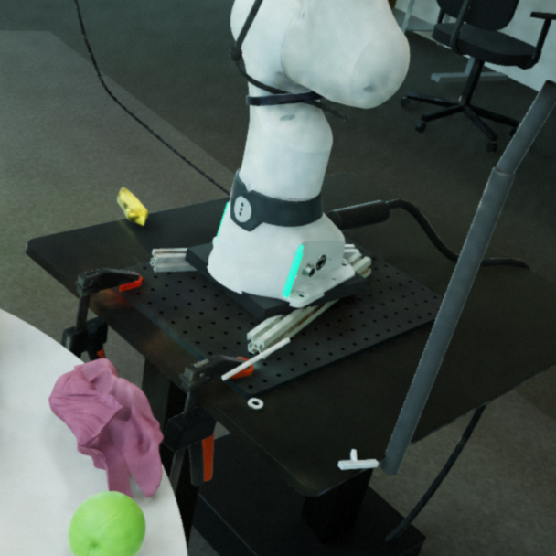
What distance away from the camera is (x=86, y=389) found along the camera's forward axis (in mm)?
992

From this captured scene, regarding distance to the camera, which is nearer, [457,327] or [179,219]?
[457,327]

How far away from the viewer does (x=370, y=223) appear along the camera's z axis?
4.488ft

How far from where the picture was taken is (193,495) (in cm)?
136.3

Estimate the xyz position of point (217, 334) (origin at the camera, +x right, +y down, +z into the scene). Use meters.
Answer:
(-0.080, 0.074, 1.179)

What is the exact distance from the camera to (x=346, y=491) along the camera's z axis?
1696 millimetres

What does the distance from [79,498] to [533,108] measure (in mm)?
599

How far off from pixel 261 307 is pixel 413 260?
0.43m

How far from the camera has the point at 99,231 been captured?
53.86 inches

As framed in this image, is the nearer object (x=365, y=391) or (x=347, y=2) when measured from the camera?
(x=347, y=2)

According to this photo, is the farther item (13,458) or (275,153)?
(275,153)

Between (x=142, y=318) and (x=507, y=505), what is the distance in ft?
4.61

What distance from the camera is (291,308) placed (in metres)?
1.22

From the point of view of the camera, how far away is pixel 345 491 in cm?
169.4

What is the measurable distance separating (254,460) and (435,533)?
501 mm

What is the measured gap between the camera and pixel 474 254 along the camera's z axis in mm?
919

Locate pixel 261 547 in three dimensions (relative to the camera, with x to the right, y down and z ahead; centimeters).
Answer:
(-3.1, 51.6, 171.2)

